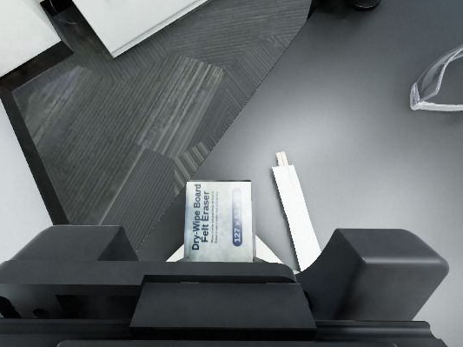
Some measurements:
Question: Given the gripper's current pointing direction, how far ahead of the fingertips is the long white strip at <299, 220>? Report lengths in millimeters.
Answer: About 42 mm.

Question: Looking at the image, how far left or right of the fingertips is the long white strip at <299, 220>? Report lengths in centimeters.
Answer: It's 7.4 cm to the right.

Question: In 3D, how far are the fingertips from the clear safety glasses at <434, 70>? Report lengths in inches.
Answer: It measures 10.1 in.

